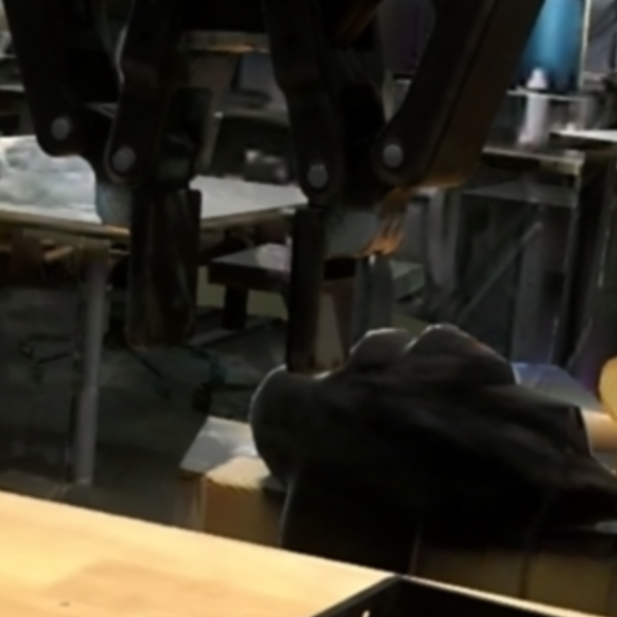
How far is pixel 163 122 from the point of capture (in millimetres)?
442

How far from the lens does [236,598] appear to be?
914 millimetres

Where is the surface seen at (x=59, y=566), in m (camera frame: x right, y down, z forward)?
(-0.124, 0.128, 0.935)

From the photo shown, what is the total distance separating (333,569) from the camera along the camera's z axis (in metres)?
0.98

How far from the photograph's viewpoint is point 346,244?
0.42m

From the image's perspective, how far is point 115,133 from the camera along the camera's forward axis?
0.44 metres

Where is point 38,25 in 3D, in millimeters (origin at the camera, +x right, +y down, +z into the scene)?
(-64, -67, 452)

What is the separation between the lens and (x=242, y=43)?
0.43 meters

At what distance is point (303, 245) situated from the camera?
1.396 ft

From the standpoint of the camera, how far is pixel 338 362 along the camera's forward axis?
0.44 metres

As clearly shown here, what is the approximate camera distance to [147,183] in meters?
0.45

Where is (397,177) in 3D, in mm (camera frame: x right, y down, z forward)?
(19, -28, 411)
